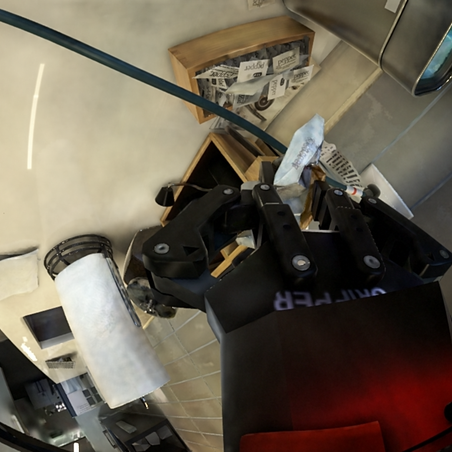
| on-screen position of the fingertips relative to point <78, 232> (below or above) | above |
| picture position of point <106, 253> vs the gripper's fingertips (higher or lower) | lower |
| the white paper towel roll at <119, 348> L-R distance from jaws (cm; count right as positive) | -24.5 |
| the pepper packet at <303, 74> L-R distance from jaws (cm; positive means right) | 5.4 |
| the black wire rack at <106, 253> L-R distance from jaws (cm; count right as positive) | -30.7 |
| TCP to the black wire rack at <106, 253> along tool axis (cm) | 18.7 |
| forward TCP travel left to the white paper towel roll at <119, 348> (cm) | 1.9 |
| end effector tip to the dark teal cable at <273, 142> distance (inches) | 3.0 |
